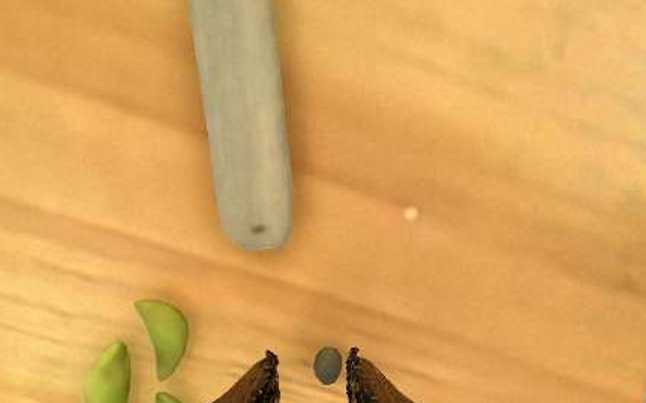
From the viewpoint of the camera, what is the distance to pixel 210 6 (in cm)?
10.0

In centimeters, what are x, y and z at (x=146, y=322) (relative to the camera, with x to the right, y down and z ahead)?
(-5.1, 3.5, 12.7)

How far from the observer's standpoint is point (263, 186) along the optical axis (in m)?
0.112

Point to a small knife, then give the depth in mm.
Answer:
(260, 131), 109 mm

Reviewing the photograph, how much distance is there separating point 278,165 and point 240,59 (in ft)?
0.086

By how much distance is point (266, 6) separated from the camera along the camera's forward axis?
102 mm

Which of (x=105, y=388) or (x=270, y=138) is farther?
(x=105, y=388)

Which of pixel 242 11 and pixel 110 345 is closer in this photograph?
pixel 242 11

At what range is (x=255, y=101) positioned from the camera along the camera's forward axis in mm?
106

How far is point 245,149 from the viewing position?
0.358 feet

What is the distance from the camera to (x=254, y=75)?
0.105 m

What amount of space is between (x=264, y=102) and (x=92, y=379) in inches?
3.85

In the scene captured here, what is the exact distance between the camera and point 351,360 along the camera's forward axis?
12.0 centimetres

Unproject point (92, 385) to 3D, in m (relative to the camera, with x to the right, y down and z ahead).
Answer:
(-0.069, 0.055, 0.131)

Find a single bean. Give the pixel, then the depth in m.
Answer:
[327, 361], 0.134 m

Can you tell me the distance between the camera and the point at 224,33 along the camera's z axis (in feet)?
0.334

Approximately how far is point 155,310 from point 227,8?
8.3cm

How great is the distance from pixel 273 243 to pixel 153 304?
0.040 m

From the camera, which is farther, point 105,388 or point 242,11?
point 105,388
